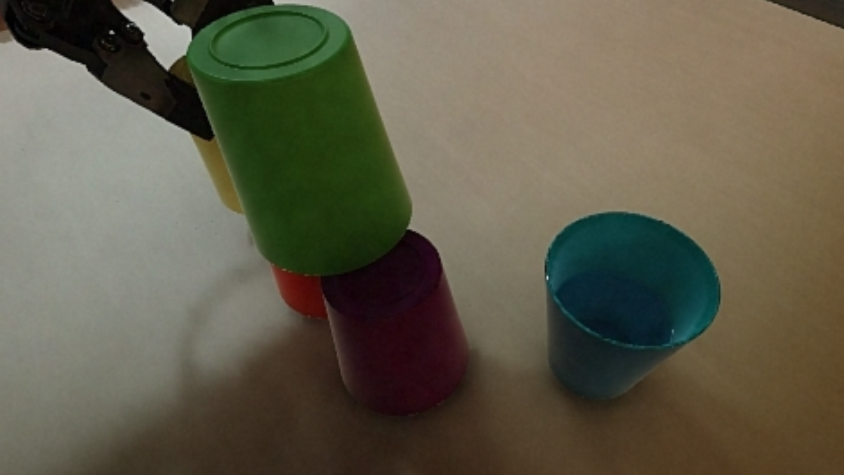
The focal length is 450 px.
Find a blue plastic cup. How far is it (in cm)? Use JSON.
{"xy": [613, 271], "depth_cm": 24.4}
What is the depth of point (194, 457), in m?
0.231
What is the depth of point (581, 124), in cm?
39.2
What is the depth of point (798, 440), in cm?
23.6
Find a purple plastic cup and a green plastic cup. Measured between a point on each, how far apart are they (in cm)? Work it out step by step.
Purple plastic cup: at (370, 319), depth ≈ 18.3 cm
Green plastic cup: at (327, 201), depth ≈ 16.8 cm
Offset across the image ≈ 4.7 cm
Depth offset = 18.3 - 16.8 = 1.5 cm
Straight-line distance = √(offset across the image² + depth offset²) = √(4.7² + 1.5²) = 4.9 cm
